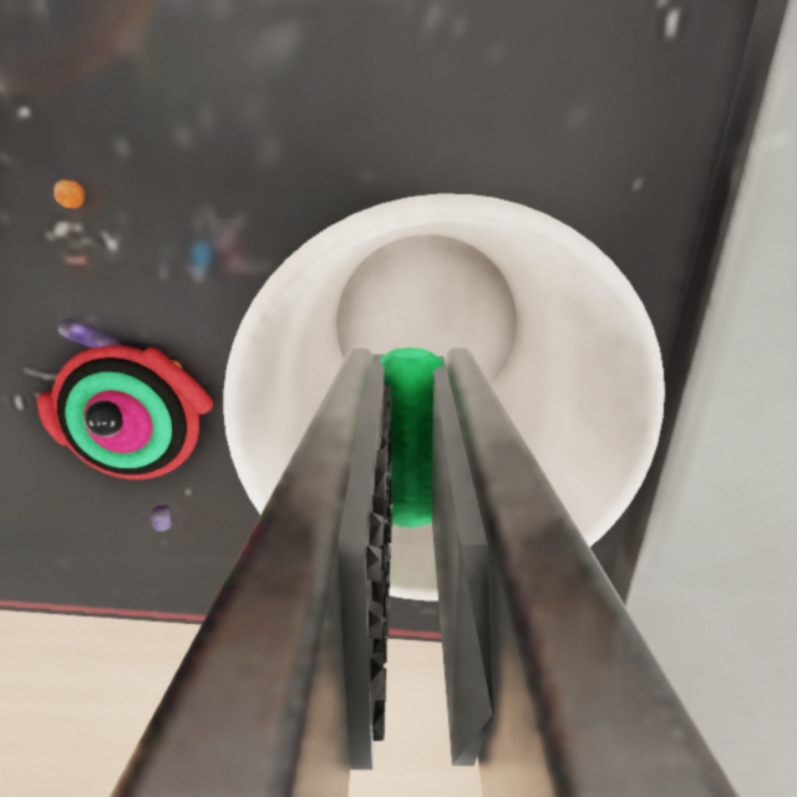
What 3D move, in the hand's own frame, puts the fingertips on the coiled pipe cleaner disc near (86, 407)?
Left 9.0 centimetres / down 2.1 centimetres / forward 5.7 centimetres

